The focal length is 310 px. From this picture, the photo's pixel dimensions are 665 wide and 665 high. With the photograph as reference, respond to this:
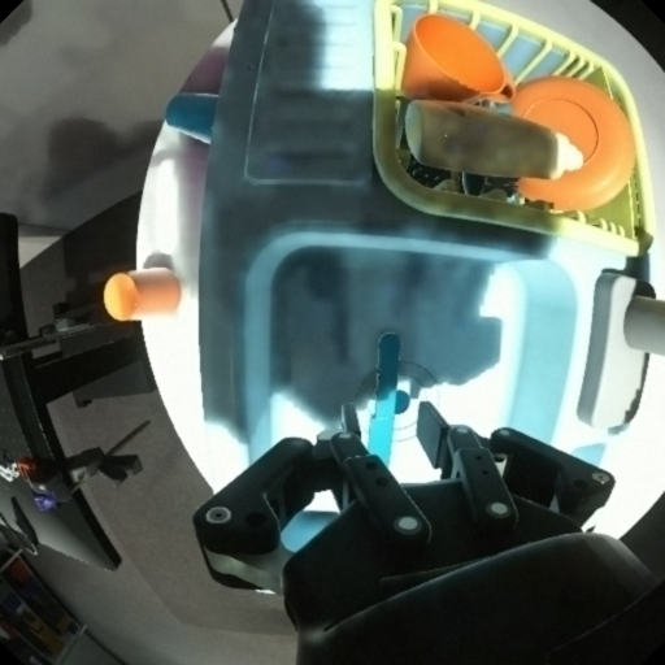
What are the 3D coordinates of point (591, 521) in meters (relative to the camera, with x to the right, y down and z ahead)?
(0.088, 0.064, 0.066)

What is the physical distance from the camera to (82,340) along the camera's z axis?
1.11 metres

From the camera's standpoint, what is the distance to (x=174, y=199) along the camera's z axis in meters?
0.21

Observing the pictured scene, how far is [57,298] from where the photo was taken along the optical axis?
4.195ft

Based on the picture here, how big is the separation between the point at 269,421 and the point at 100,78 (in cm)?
93.6

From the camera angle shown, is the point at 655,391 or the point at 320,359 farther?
the point at 655,391

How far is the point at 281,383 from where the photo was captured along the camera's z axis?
0.619 ft

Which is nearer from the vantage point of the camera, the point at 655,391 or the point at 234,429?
the point at 234,429

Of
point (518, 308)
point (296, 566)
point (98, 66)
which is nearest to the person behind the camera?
point (296, 566)

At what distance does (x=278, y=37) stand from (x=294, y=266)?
0.13 m

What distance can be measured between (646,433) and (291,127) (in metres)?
0.50

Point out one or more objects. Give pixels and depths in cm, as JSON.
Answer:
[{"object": "orange cup", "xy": [156, 283], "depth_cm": 18.8}, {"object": "toy knife", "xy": [383, 437], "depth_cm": 19.5}, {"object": "yellow dish rack", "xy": [627, 224], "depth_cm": 11.4}]

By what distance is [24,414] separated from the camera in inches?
11.27

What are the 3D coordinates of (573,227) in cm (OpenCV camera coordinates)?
(11.3, -4.9, 11.0)

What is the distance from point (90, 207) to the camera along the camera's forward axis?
1101 mm

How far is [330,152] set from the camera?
113mm

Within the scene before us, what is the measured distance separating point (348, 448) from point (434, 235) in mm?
91

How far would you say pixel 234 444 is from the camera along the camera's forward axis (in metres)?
0.14
